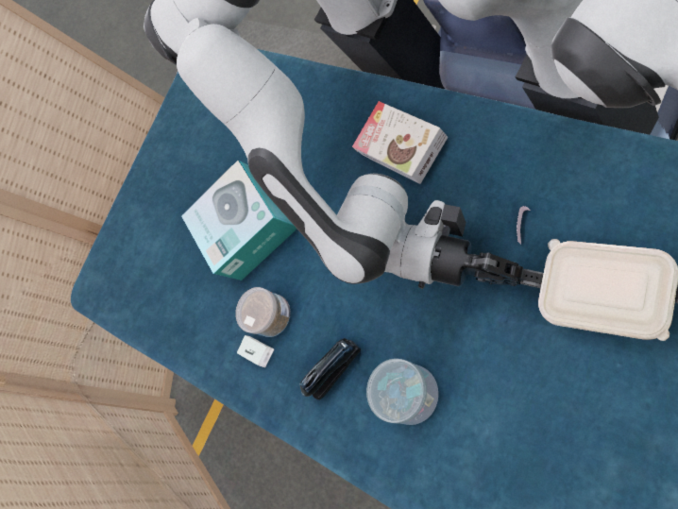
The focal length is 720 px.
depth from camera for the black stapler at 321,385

127 centimeters

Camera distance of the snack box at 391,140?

131 centimeters

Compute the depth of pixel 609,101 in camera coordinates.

68 centimeters

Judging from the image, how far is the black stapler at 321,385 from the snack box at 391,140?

46 centimeters

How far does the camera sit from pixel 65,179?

203 centimeters

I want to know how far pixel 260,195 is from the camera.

138 centimeters

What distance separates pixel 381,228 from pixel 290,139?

18 centimeters

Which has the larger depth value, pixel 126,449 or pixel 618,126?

pixel 126,449

